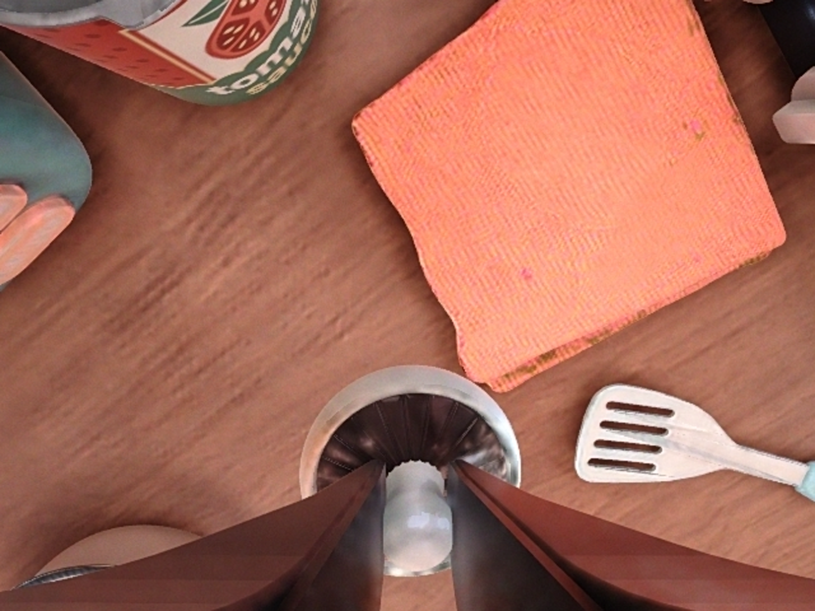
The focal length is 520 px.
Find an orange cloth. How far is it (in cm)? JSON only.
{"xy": [581, 214], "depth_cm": 15.9}
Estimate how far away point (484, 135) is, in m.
0.155
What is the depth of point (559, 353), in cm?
17.4
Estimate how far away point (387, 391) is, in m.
0.098
